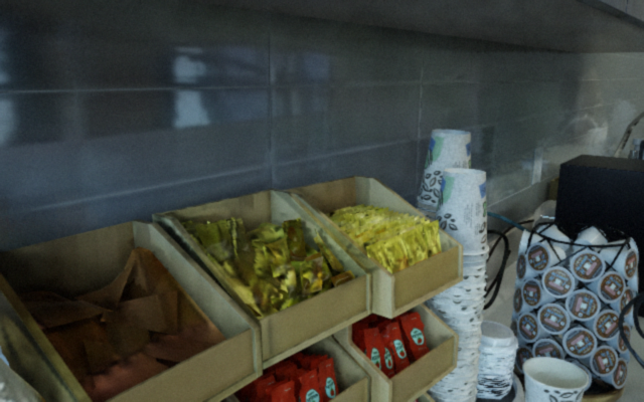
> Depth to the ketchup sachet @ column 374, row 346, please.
26 inches
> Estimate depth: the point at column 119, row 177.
22 inches
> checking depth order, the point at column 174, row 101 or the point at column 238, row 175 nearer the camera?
the point at column 174, row 101
